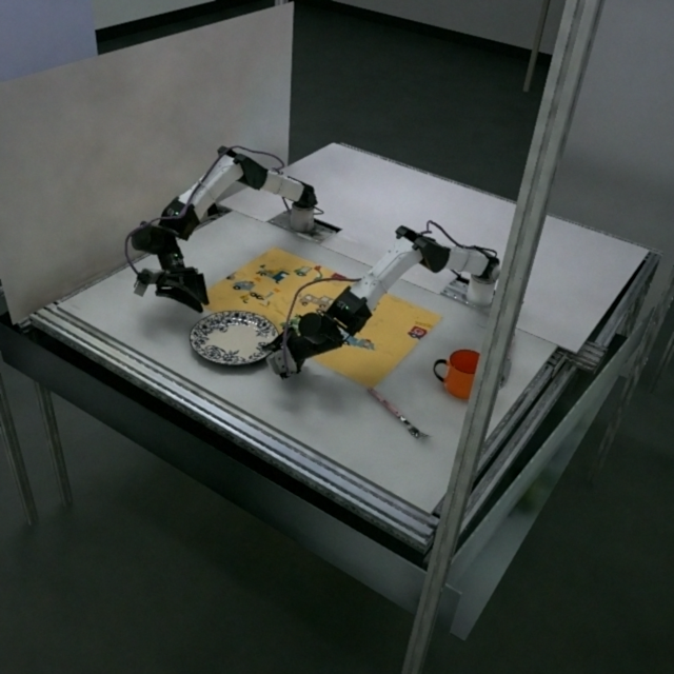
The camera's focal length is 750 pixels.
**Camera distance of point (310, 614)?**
2.11 m

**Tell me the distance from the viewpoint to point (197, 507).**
2.39 m

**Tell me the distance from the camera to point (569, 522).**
2.45 m

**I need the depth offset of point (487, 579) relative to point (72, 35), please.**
-1.22 m

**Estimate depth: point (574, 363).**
1.94 m

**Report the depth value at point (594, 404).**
1.99 m

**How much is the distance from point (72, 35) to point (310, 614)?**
2.19 m

